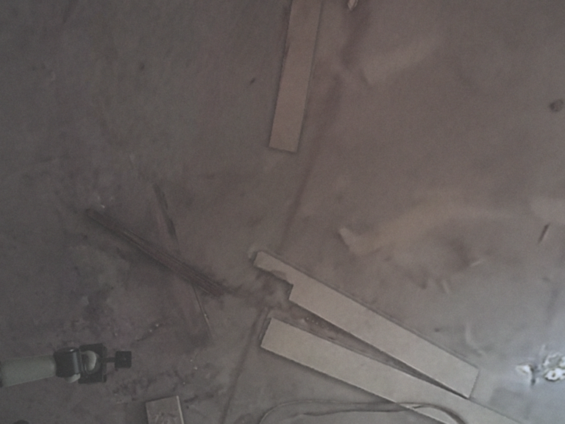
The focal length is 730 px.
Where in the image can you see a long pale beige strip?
[403, 344]

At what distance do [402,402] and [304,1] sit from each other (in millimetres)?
1351

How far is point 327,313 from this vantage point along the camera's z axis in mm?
2237

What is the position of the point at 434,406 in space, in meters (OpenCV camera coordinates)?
(0.459, 0.588, 2.216)

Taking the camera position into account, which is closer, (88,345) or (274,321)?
(88,345)

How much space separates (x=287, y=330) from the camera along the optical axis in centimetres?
220.7

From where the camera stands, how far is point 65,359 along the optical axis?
1.734 meters

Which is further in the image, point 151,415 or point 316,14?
point 316,14

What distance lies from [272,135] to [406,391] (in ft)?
2.955

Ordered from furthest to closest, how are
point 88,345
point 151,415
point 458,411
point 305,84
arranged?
point 305,84 > point 458,411 > point 151,415 > point 88,345

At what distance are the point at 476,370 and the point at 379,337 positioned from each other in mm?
321

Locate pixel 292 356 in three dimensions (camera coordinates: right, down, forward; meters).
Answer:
(0.030, 0.432, 2.190)

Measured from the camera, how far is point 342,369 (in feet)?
7.227

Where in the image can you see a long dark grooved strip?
[168,263]

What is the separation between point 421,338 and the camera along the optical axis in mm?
2263

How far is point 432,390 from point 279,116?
3.218 feet

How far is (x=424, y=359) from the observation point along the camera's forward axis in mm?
2248

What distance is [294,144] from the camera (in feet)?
7.754

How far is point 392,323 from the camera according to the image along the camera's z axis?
226.1 centimetres
